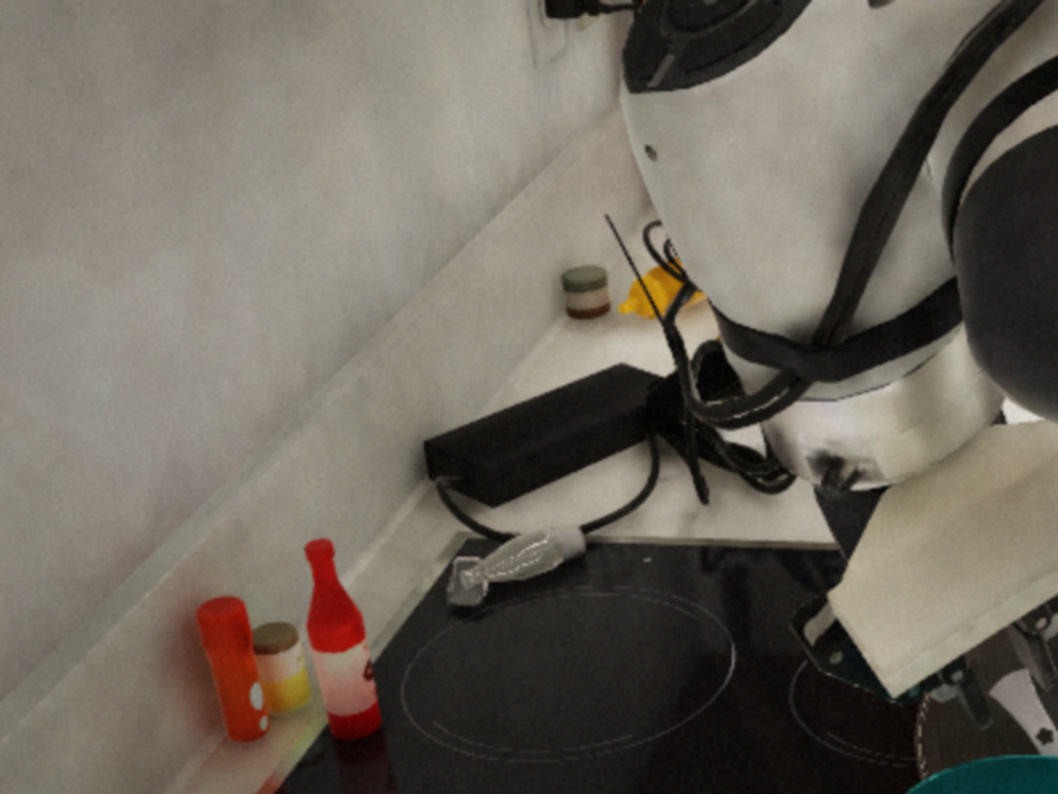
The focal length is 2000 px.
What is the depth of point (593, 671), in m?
1.043
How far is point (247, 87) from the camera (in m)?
1.088
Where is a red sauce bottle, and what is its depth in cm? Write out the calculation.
Location: (352, 701)
Opposite edges: (316, 538), (360, 737)
Apparent span = sqrt((360 - 316)**2 + (737 - 538)**2) = 204 px
True span ~ 10.7 cm
Depth = focal length * true span / apparent span = 2000 * 10.7 / 204 = 104.9 cm
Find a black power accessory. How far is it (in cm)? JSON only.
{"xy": [603, 430], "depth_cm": 127.9}
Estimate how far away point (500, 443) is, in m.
1.263
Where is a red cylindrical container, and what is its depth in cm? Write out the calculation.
Location: (238, 683)
Opposite edges: (216, 597), (252, 741)
Apparent span = sqrt((252 - 216)**2 + (741 - 597)**2) = 148 px
True span ~ 7.8 cm
Depth = focal length * true span / apparent span = 2000 * 7.8 / 148 = 105.4 cm
